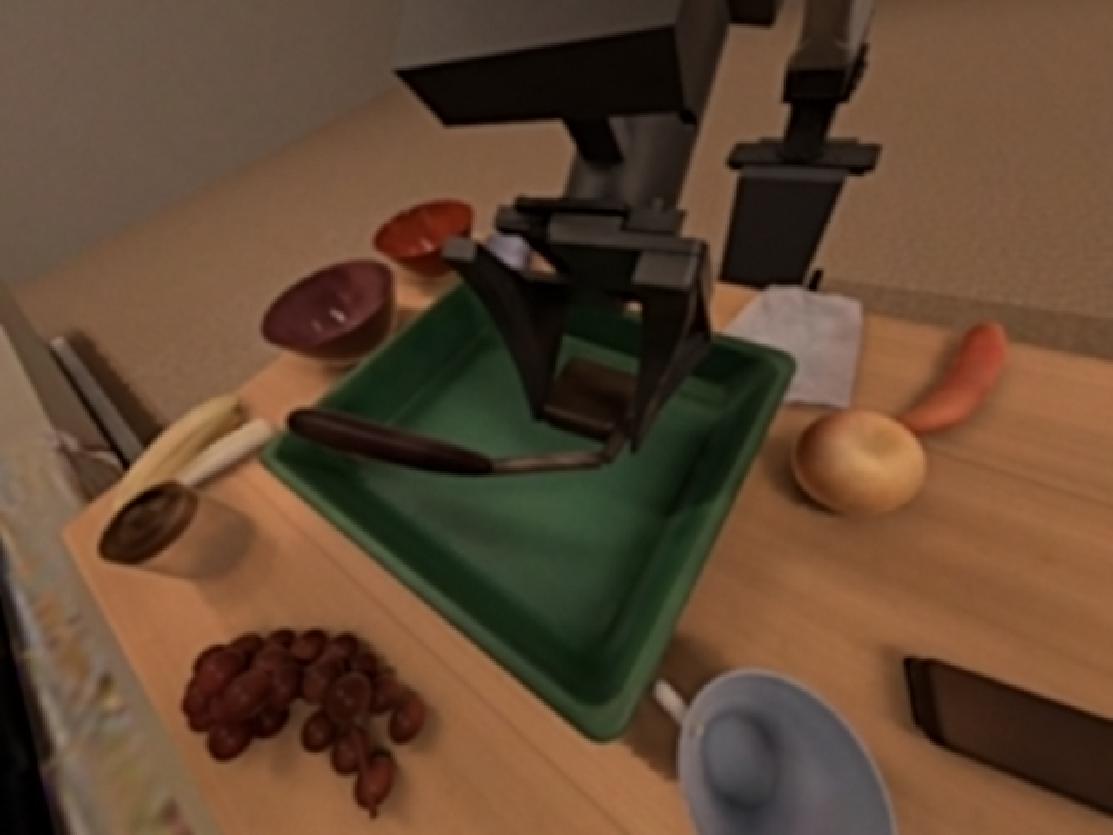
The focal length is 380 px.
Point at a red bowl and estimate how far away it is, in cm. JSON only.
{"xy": [418, 225], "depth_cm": 56.3}
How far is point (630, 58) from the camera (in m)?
0.09
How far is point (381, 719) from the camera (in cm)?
24.3
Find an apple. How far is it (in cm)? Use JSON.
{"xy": [859, 463], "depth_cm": 22.8}
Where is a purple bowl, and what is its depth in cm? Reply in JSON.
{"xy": [301, 317], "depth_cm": 46.5}
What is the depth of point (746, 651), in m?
0.23
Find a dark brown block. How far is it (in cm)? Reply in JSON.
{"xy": [1030, 734], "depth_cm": 17.4}
